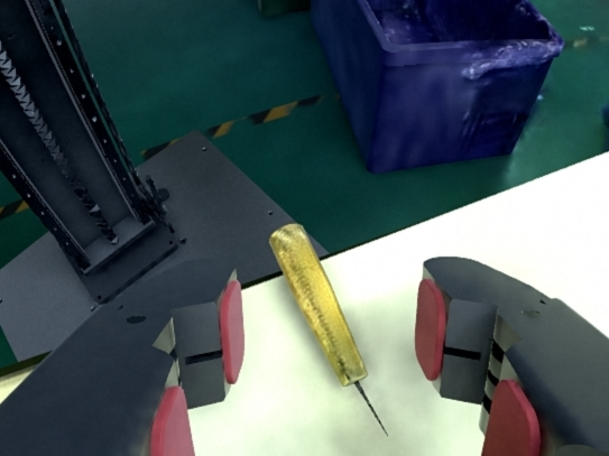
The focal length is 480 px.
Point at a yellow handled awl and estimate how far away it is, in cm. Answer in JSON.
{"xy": [284, 244], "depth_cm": 22.1}
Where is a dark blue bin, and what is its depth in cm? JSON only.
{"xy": [486, 59], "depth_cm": 104.9}
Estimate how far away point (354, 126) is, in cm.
141.2
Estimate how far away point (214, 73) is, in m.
1.59
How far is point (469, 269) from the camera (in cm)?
17.7
